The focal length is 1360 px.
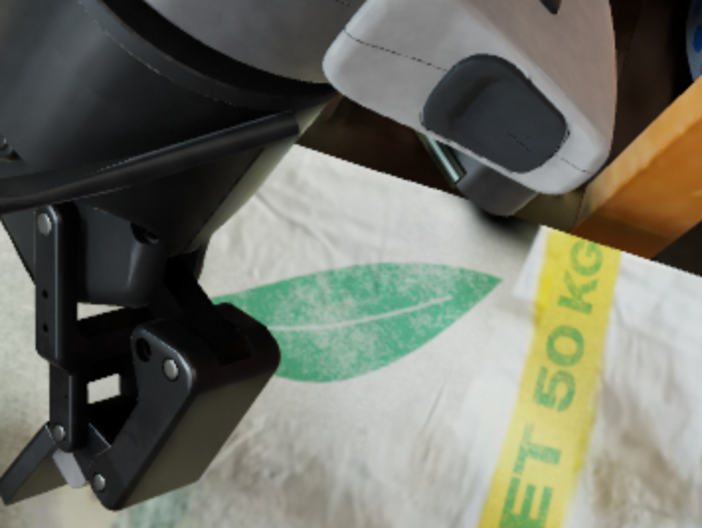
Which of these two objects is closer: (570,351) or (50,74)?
(50,74)

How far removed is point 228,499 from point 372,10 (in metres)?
0.44

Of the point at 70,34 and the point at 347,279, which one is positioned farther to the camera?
the point at 347,279

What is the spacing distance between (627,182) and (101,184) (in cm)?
56.0

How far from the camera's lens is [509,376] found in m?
0.72

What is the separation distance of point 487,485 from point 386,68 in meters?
0.46

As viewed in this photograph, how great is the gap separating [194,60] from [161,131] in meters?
0.02

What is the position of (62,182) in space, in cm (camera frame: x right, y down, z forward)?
(-5.8, -1.7, 27.9)

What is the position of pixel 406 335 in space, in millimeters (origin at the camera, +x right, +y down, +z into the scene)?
(29, 37, 709)

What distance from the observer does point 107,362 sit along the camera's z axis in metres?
0.36

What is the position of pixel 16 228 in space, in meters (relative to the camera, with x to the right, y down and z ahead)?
(-0.086, -0.009, 0.354)

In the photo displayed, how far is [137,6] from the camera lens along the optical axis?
27.4 centimetres

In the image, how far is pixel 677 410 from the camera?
73.0 cm

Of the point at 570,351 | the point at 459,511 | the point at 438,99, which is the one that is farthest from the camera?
the point at 570,351

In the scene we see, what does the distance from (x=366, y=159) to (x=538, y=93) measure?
1.874ft

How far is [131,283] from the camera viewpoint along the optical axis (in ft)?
1.06

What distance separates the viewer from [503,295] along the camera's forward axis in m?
0.73

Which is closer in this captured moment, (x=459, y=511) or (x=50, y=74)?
(x=50, y=74)

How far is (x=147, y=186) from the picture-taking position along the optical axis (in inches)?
11.74

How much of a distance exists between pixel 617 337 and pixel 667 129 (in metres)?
0.12

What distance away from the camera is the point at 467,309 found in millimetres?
725

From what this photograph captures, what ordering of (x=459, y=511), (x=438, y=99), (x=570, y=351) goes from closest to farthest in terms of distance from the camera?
(x=438, y=99) < (x=459, y=511) < (x=570, y=351)

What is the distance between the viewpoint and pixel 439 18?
256 millimetres
